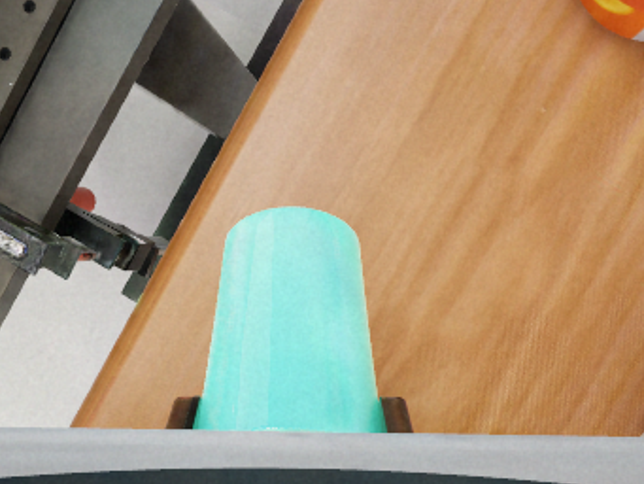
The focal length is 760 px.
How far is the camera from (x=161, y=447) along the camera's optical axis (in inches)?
0.75

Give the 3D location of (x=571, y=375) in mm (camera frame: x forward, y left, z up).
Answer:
(305, -99, -53)

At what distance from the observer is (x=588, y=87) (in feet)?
1.00

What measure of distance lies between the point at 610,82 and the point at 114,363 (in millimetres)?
234

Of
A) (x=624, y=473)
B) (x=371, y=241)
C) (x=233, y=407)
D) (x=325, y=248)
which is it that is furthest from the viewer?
(x=371, y=241)

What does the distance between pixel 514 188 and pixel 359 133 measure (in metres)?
0.07

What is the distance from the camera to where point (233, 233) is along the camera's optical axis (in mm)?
214

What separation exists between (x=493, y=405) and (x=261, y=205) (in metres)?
0.12

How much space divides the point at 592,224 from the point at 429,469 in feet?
1.00

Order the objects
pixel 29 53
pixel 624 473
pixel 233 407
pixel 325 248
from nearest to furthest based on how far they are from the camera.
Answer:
pixel 624 473 < pixel 233 407 < pixel 325 248 < pixel 29 53

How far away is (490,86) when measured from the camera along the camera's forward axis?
0.31 meters

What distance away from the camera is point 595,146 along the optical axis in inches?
11.99

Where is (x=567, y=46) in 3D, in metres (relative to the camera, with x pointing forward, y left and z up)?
(0.306, -0.098, 0.078)

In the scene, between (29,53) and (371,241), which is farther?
(29,53)

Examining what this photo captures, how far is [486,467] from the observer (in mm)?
18

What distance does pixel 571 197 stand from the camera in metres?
0.30

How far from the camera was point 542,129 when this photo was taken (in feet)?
1.00

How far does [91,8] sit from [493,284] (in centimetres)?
23.4

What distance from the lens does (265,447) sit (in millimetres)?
19

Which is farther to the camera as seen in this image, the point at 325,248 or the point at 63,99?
the point at 63,99

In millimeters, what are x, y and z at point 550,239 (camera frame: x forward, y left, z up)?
(306, -91, 1)
